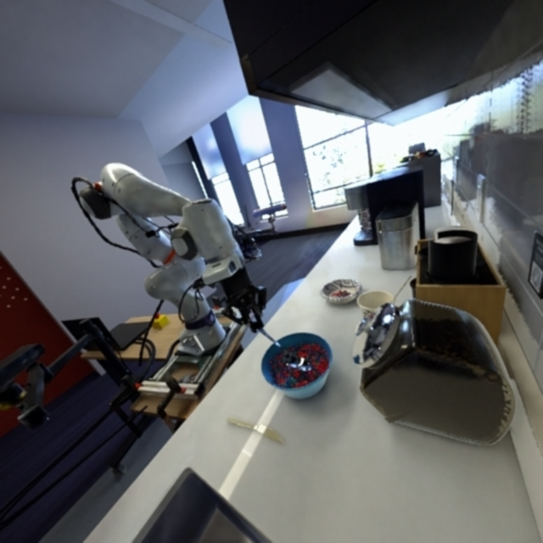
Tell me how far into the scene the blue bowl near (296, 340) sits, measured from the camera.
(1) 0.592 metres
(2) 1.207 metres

1

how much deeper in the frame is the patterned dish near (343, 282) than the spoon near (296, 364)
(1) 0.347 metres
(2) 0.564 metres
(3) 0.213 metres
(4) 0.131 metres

1

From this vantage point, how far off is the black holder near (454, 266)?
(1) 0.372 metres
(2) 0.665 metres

1

